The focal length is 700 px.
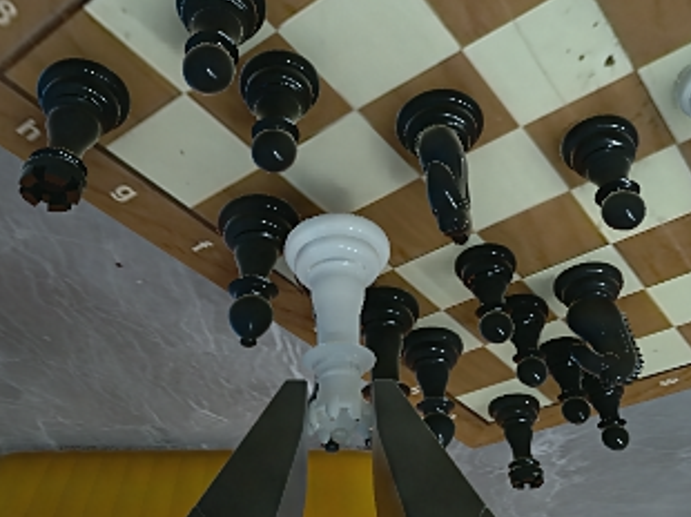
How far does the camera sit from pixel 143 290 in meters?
0.22

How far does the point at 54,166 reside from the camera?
12.1cm

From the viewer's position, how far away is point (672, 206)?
171 millimetres

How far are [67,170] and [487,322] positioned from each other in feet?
0.34

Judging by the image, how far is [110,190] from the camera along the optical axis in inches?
6.48

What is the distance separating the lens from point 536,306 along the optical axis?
199mm

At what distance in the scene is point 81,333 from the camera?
0.24m

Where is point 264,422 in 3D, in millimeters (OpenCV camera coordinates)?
(-13, 25, 112)

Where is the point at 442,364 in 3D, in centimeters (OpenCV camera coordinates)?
(2.9, 3.1, 21.2)

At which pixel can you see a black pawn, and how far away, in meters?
(215, 3), 0.115 meters

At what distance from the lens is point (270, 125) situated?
126 mm

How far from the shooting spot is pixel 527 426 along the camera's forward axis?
0.25m
